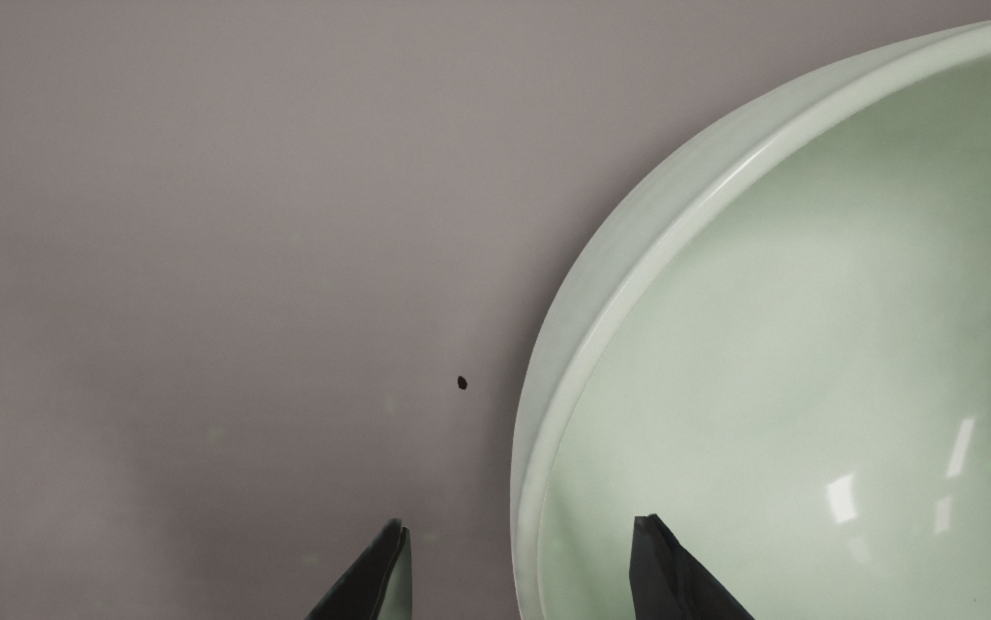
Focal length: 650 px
Estimate the left/right move needed to align the gripper with the surface at (x=132, y=199). Left 0.068 m.
I'm teleoperating. How do I nudge the gripper in its own frame to get to the surface at (x=405, y=176)? Left 0.021 m; up 0.035 m; forward 0.059 m.
Is the surface at (x=953, y=99) positioned to the left or right of the gripper in this frame? Right.
Is the surface at (x=953, y=99) higher or lower than the gripper's aim point in the wrist camera, and by what distance? Up 0.050 m.
Is the surface at (x=132, y=199) still farther away than 0.073 m along the line the tool tip is pointing? No.
Where does the surface at (x=132, y=199) lie vertically with respect to the gripper's line of approach, according to the wrist camera? Up 0.033 m.
If the gripper moves 0.027 m in the direction it points, is it still short of the surface at (x=953, y=99), or not? Yes.
